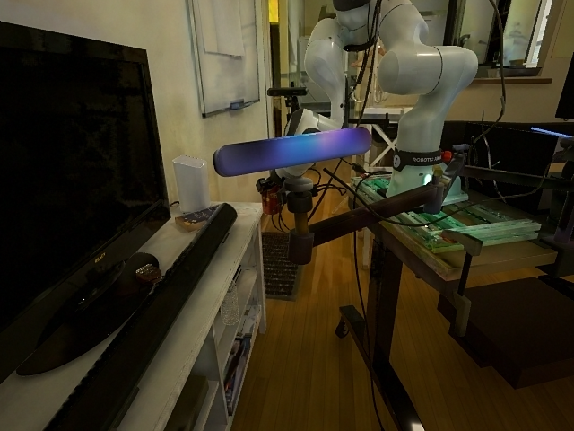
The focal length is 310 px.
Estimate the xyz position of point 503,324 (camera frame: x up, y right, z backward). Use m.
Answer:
(-0.421, 0.836, -1.208)

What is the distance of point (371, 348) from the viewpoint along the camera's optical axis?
1128 millimetres

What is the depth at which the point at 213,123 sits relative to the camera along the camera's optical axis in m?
1.776

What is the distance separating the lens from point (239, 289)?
126.3cm

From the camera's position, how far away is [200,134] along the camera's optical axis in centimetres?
161.7

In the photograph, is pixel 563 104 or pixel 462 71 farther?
pixel 563 104

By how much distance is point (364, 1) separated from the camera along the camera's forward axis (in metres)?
0.859

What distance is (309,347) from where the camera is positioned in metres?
1.448

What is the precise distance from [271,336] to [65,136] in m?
1.220

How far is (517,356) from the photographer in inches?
42.09

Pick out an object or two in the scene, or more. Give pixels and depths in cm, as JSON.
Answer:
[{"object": "white router tower", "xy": [191, 179], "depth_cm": 115.5}, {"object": "black soundbar", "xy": [91, 409], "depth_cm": 42.8}]

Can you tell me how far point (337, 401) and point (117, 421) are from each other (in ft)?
3.090

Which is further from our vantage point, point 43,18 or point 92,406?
point 43,18

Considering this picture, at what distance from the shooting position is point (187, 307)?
0.724 m

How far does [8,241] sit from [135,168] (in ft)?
1.331

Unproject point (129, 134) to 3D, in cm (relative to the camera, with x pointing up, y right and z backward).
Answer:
(21.5, -41.7, -82.9)

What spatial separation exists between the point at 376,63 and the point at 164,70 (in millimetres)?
1665

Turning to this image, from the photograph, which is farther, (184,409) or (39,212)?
(184,409)
